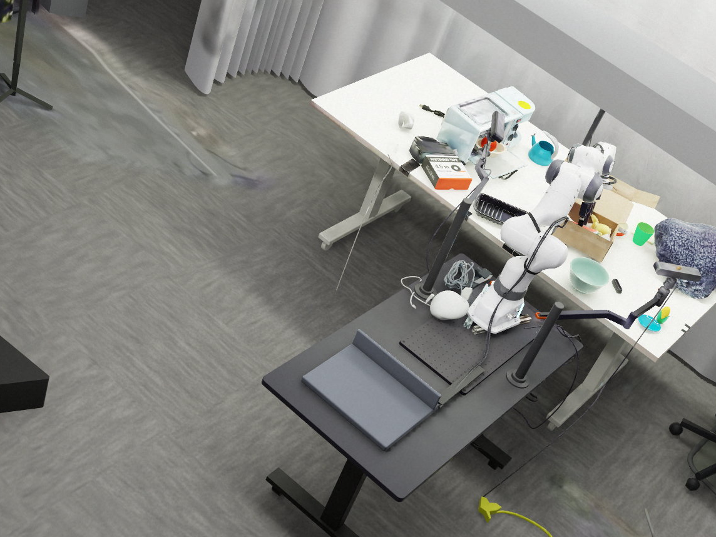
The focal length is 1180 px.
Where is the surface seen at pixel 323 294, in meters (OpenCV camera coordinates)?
(-0.158, 0.118, 5.383)

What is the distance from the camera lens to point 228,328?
5029 millimetres

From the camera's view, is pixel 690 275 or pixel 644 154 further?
pixel 644 154

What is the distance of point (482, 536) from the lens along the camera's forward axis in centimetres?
459.7

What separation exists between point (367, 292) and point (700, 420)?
5.517ft

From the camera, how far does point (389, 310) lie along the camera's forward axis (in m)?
4.301

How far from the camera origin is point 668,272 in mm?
4127

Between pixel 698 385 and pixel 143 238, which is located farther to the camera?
pixel 698 385

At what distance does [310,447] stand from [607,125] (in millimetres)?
2159

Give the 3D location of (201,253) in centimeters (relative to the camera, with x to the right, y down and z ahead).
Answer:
(-70.5, -6.6, 533.9)

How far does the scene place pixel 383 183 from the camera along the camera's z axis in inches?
221.13

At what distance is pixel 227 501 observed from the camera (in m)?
4.351

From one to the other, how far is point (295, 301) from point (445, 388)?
136.4cm

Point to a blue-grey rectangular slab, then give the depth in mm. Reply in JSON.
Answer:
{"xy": [372, 376], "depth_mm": 3977}

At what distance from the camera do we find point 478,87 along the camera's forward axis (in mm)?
5652

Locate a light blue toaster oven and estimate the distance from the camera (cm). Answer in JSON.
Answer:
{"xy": [525, 108], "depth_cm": 520.2}

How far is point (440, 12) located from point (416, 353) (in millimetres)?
2407

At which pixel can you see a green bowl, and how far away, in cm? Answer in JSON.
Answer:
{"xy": [593, 275], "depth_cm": 470.3}

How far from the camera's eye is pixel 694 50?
5.191 meters

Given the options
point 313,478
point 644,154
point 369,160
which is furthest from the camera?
point 369,160
